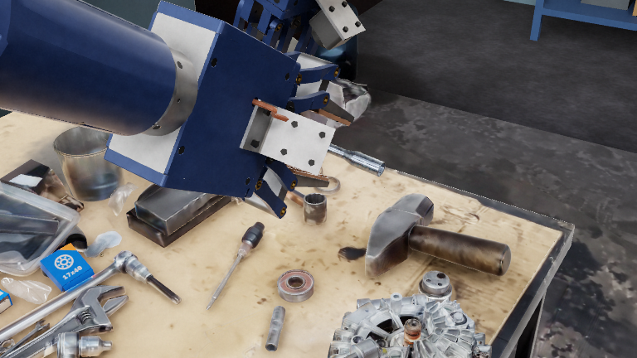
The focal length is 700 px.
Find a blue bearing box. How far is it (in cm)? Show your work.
Pixel: (65, 277)
Edge pixels: (49, 277), (83, 258)
Apparent size = sqrt((83 - 49)^2 + (277 - 258)^2) = 39 px
Actual size: about 4.0 cm
Depth = focal length * actual size / apparent size = 700 * 4.0 / 39 = 71.8 cm
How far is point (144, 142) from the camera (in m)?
0.33
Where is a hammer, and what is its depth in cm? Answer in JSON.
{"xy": [403, 237], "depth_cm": 77.8}
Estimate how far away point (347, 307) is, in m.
0.74
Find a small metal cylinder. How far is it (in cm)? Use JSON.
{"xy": [274, 323], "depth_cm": 70.1}
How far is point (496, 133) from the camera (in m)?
2.40
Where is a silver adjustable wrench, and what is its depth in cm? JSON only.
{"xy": [94, 316], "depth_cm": 71.6}
